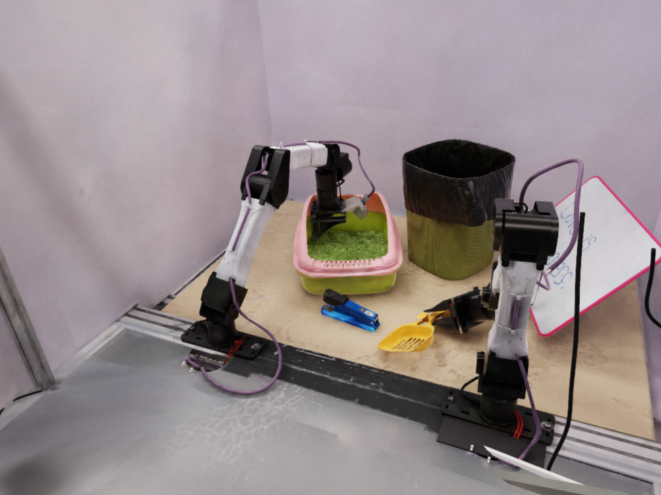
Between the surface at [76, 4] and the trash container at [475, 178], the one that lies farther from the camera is the trash container at [475, 178].
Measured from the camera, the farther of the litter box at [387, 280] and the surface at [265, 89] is the surface at [265, 89].
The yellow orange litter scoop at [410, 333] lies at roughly one hundred eighteen centimetres from the camera.
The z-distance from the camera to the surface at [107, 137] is one hundred sixteen centimetres.
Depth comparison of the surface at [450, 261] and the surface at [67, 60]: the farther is the surface at [450, 261].
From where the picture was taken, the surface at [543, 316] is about one hundred sixteen centimetres away.
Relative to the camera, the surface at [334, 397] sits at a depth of one hundred three centimetres.
